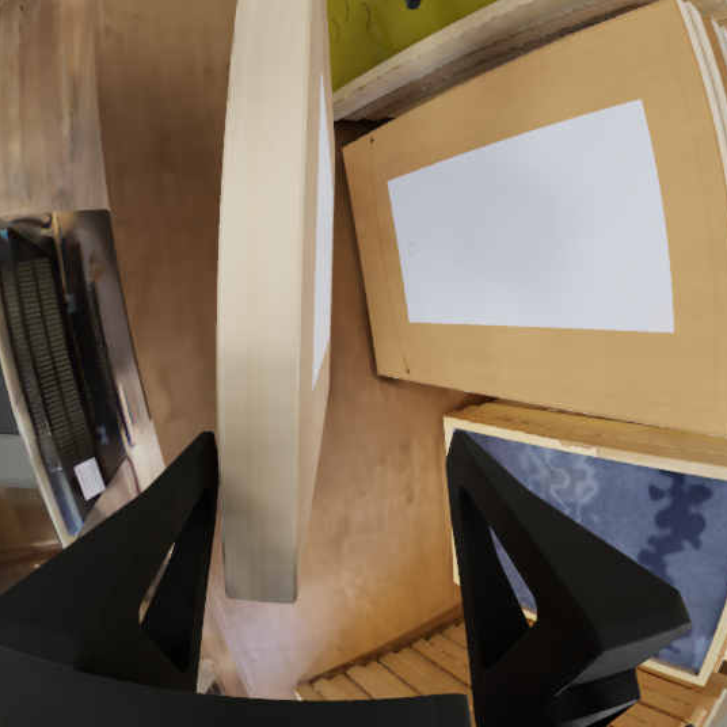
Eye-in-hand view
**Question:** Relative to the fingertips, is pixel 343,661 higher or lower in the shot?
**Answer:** lower

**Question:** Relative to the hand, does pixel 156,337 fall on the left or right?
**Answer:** left

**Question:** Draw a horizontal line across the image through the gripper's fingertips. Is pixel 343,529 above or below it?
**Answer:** below

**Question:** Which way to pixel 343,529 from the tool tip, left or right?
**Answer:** right

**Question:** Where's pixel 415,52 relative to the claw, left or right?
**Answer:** right

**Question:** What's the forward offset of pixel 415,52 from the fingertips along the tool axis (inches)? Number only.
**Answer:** 9.6

